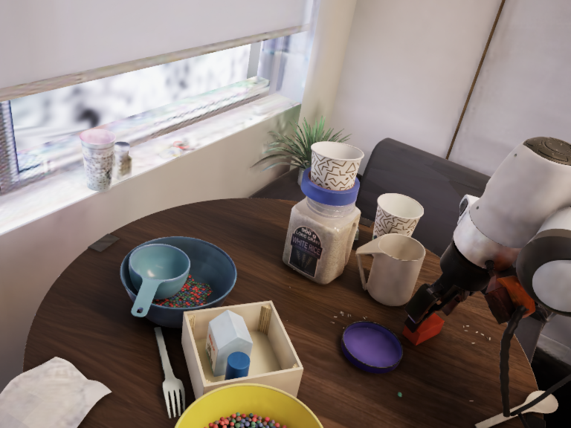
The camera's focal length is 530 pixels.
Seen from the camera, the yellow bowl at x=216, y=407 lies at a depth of 0.627 meters.
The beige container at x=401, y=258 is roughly 0.107 meters across.
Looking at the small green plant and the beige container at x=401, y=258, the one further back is the small green plant.
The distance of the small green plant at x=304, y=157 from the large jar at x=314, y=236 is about 1.279 meters.
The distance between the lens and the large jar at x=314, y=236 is 0.885 meters.
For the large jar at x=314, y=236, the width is 0.124 meters.
